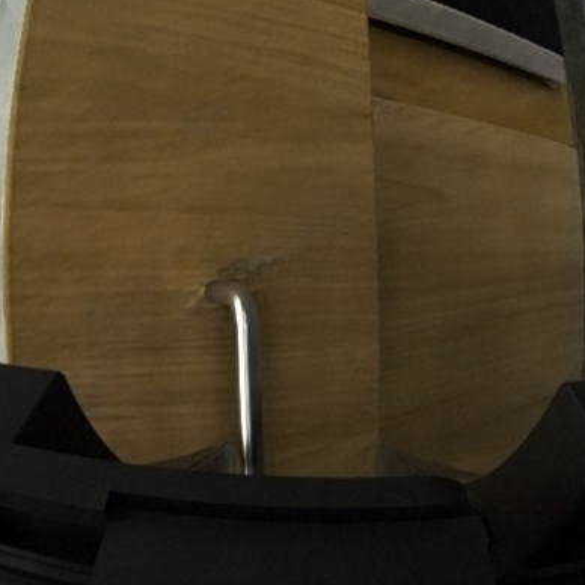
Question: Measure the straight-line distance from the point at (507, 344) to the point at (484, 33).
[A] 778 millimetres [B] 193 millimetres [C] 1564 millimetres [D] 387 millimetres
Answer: [D] 387 millimetres

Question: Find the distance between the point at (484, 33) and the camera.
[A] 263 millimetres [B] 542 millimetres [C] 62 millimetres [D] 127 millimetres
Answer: [B] 542 millimetres

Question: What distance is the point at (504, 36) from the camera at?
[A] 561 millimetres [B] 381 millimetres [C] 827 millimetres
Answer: [A] 561 millimetres

